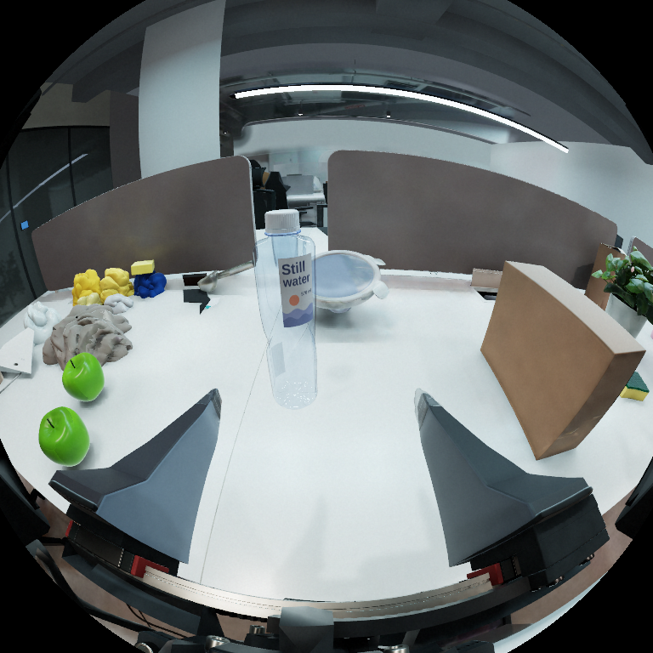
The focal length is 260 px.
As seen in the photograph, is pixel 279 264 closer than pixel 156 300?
Yes

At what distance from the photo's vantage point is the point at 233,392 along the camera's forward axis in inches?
13.23

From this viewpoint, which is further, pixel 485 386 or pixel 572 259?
pixel 572 259

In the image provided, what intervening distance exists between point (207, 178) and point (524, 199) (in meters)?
0.901

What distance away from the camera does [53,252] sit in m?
0.627

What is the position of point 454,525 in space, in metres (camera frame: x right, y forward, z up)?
(0.046, 0.065, -0.072)

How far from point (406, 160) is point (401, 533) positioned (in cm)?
71.1

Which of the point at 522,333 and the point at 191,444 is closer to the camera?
the point at 191,444

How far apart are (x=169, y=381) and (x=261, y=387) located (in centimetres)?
15.5

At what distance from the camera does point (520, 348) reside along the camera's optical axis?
0.285m

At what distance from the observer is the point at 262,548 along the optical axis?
6.54 inches

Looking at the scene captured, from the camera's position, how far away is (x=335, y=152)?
525 mm

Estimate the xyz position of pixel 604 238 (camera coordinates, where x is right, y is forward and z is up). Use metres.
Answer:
(1.097, 0.540, 0.348)

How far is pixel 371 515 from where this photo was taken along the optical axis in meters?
0.197

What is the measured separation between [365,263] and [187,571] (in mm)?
539

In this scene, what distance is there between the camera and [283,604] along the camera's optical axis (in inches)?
1.40

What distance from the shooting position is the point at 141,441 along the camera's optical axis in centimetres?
24.8
